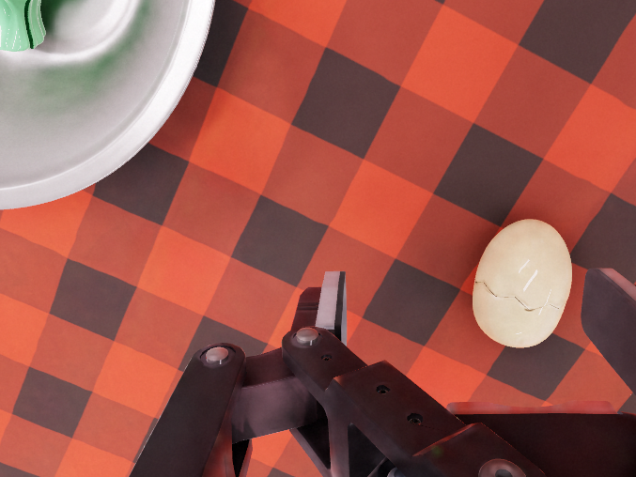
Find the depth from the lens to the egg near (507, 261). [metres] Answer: 0.231
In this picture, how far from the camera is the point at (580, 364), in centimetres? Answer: 28.5
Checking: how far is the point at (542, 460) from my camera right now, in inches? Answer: 3.2
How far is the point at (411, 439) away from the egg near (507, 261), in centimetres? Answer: 17.0
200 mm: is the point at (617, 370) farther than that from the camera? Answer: no
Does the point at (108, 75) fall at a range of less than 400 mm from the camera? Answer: yes
